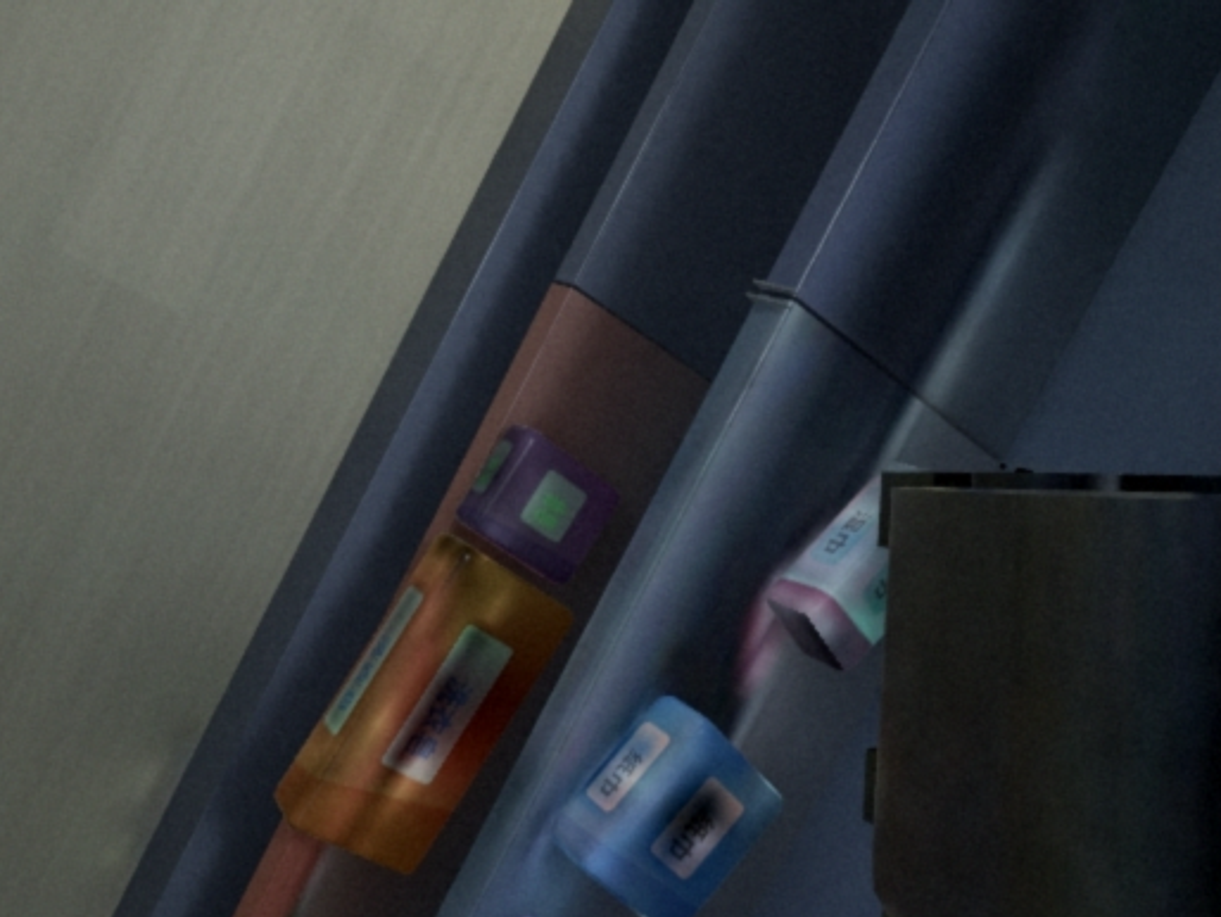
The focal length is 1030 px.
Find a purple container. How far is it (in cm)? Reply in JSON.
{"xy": [568, 500], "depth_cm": 103.3}
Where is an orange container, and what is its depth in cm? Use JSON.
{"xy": [395, 787], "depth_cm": 101.8}
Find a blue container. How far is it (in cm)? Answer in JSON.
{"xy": [687, 818], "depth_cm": 75.7}
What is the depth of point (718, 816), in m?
0.769
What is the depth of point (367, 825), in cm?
101.6
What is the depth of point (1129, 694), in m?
0.033
